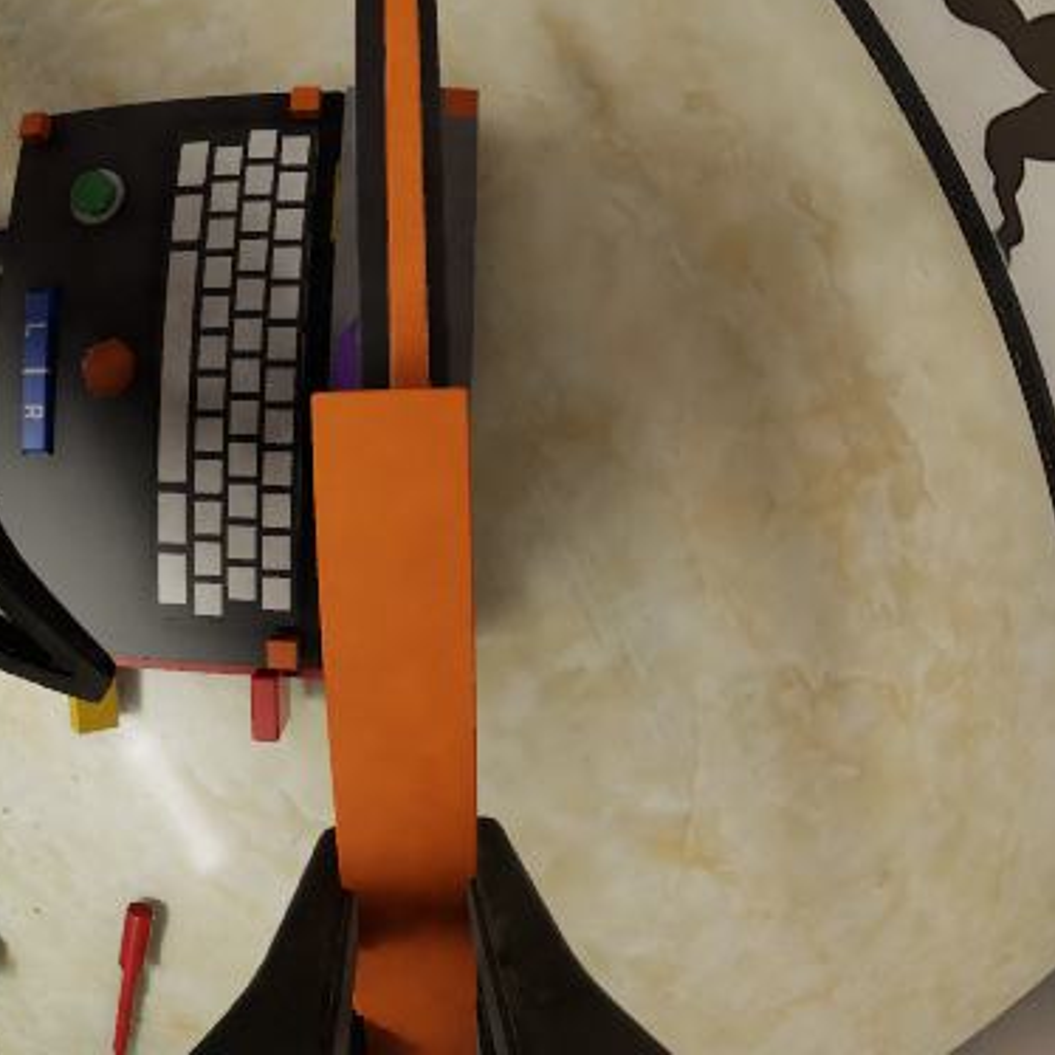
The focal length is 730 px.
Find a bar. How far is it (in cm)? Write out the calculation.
Position in the image: (382, 610)
Endpoints: (327, 725), (476, 720)
Span in the image = sqrt((476 - 327)^2 + (725 - 720)^2) = 149 px
Actual span: about 1.6 cm
Depth = focal length * actual span / span in the image = 730 * 1.6 / 149 = 7.8 cm
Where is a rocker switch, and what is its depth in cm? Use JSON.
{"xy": [40, 314], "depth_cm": 23.2}
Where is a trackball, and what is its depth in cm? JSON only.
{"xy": [102, 368], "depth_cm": 23.4}
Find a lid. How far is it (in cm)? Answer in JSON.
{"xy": [421, 286], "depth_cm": 9.0}
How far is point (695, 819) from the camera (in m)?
0.300
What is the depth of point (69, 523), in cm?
24.4
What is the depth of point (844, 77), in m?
0.276
